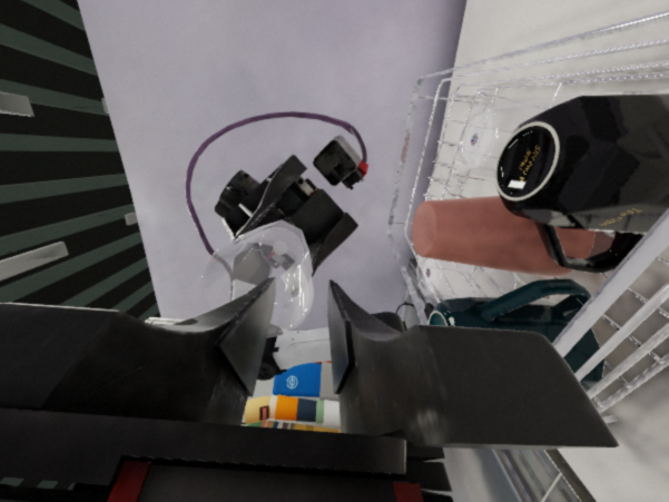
Input: Which is nearer to the fingertips of the gripper, the point at (287, 220) or the clear dish rack @ (638, 45)?
Output: The point at (287, 220)
Input: Does the end effector need a leftward or rightward shift to align with the point at (529, 196)?
Output: Right
Input: If you want to line up with the point at (574, 183), is it a left or a right move?
Output: Right
Input: How far in the gripper's pointing direction does the point at (529, 196) lie beyond the fingertips?
Output: Roughly 36 mm
